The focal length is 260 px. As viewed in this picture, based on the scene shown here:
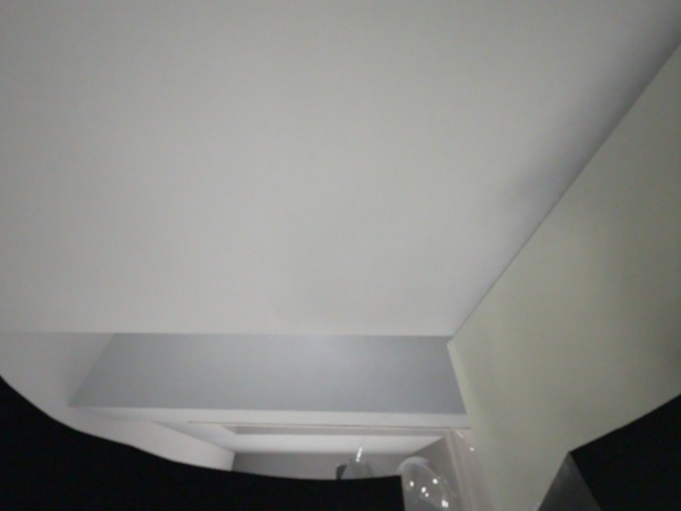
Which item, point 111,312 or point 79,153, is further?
point 111,312

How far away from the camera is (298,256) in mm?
481

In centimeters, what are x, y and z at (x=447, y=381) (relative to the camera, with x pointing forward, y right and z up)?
(156.5, 65.3, -77.2)

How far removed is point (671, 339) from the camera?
0.784 ft

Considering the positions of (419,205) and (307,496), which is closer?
(307,496)

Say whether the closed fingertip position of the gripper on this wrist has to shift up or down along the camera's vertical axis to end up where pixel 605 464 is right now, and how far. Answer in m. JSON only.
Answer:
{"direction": "up", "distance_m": 0.064}

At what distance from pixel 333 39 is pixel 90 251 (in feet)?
1.801

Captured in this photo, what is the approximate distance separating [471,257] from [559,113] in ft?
0.817

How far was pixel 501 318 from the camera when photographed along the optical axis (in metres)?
0.491

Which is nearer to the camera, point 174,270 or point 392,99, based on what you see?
point 392,99

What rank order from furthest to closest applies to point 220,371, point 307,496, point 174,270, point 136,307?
point 220,371 → point 136,307 → point 174,270 → point 307,496

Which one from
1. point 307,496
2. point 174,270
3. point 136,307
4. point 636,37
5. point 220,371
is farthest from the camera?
point 220,371

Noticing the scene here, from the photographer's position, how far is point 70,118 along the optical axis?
0.305 meters

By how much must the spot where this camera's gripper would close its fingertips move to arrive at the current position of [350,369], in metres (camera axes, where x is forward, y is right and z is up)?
(1.514, 0.057, -0.642)

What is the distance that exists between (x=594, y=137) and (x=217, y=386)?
185.5 centimetres

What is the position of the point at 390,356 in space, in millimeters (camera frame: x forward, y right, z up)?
(1666, 326, -655)

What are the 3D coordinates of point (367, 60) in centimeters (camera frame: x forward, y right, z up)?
(26.2, 2.8, 19.9)

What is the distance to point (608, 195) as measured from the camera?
0.973ft

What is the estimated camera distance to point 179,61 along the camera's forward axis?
0.264m

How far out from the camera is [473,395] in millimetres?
588

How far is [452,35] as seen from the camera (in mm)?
248

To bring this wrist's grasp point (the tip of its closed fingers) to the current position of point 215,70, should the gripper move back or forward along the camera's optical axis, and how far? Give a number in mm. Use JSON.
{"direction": "forward", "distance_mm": 176}

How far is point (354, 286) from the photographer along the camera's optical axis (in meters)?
0.548

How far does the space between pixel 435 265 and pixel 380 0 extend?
39.4cm

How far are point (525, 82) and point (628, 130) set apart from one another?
12.3 centimetres

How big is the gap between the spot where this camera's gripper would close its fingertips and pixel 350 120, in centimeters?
31.5

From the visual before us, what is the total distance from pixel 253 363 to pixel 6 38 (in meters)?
1.656
